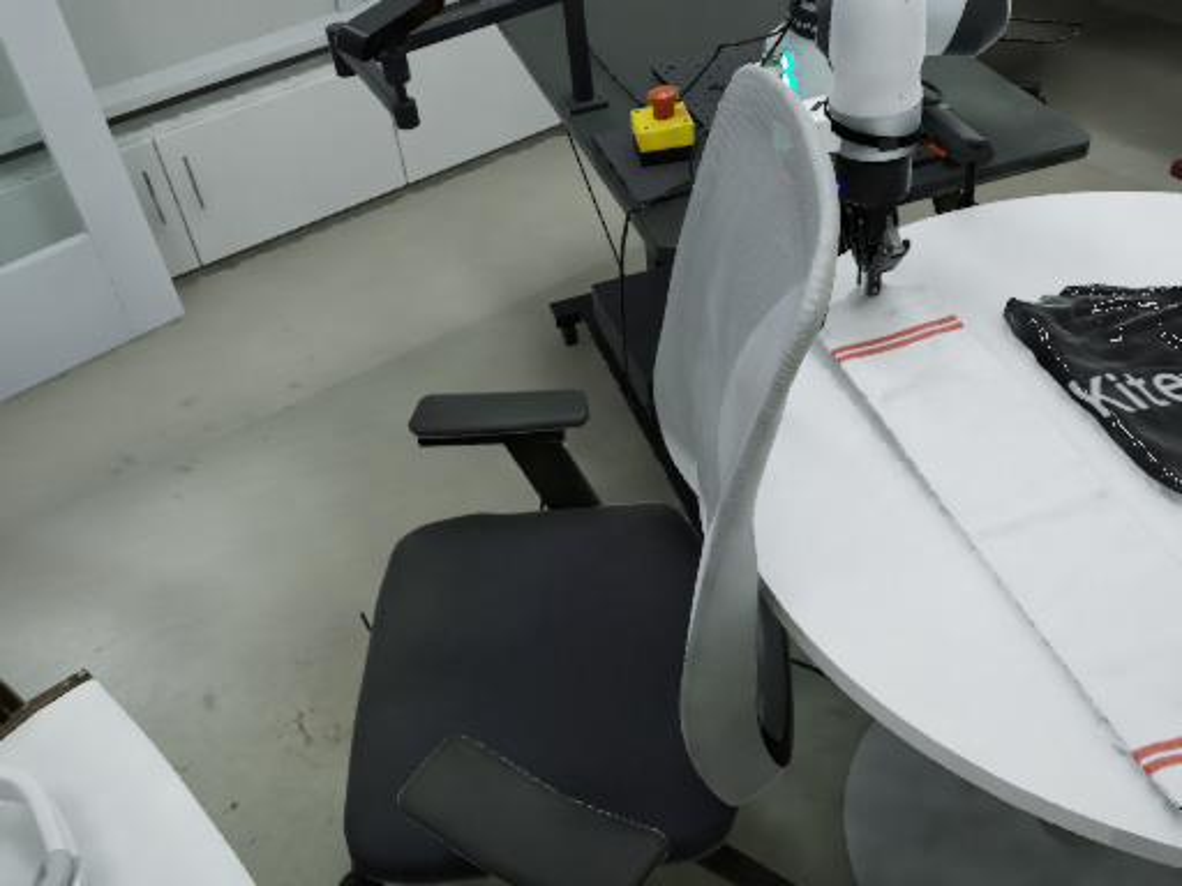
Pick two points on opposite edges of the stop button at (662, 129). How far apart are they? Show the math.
Actual span ≈ 9.8 cm
Edges: (656, 87), (668, 163)
Span in pixels = √((668 − 656)² + (163 − 87)²) = 77 px
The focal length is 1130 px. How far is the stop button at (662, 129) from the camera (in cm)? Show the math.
Distance from the camera = focal length × actual span ÷ span in pixels = 1130 × 9.8 ÷ 77 = 143.8 cm
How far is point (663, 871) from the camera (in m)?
1.58
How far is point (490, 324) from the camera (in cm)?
264.4
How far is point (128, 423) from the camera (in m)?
2.50
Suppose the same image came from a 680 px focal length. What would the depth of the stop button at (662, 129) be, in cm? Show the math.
Distance from the camera = focal length × actual span ÷ span in pixels = 680 × 9.8 ÷ 77 = 86.5 cm
